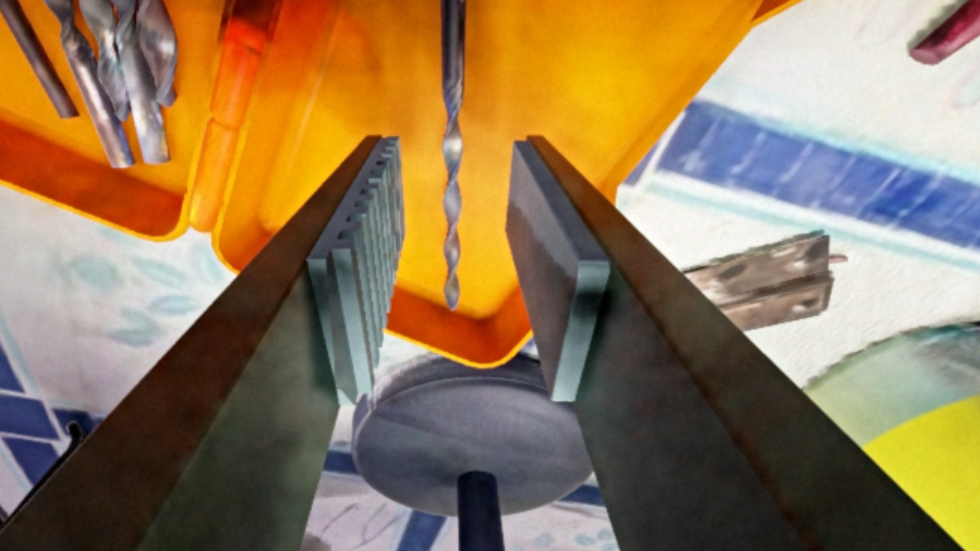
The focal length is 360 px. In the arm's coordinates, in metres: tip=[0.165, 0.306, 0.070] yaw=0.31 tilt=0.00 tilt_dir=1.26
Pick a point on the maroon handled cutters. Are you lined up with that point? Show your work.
Maroon handled cutters: at (977, 11)
Spot straight below the gripper: (452, 150)
Gap right in the picture ≈ 0.130 m
Gap up in the picture ≈ 0.035 m
Picture right, in the arm's axes = (cos(yaw), sin(yaw)) = (cos(0.31), sin(0.31)) = (0.952, 0.305)
Picture up, in the arm's axes = (-sin(yaw), cos(yaw)) = (-0.305, 0.952)
Move = gap right × picture right + gap up × picture up = 0.130 × (0.952, 0.305) + 0.035 × (-0.305, 0.952) = (0.113, 0.073) m
Goal = tip + move = (0.165, 0.306) + (0.113, 0.073) = (0.278, 0.379) m
Distance to move = √(0.113² + 0.073²) = 0.135 m
Lined up (within 0.02 m)? 0.135 ≥ 0.02, so no
